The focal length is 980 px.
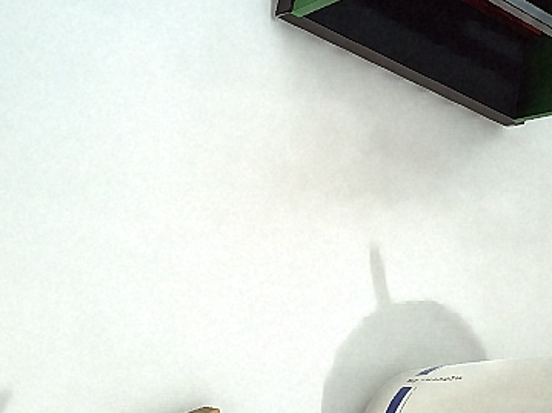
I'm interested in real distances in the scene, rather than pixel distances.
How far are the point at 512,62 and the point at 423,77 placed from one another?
41 mm

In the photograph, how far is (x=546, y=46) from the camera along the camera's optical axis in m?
0.325

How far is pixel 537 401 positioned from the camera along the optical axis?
9.22 inches

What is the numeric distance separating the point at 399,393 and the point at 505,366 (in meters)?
0.037

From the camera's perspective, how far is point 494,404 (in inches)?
9.72

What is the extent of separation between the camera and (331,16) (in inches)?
11.31

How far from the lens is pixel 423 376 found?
0.287 m

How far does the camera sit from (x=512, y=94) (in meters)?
0.328

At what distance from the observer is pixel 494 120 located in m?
0.332

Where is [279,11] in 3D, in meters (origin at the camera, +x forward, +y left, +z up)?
(0.284, -0.001, 0.057)

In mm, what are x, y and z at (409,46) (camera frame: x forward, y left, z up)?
(304, -42, 50)

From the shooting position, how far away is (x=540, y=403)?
0.233 meters

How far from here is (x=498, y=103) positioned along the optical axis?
12.76 inches

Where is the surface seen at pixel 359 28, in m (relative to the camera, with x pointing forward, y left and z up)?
(0.293, -0.025, 0.054)
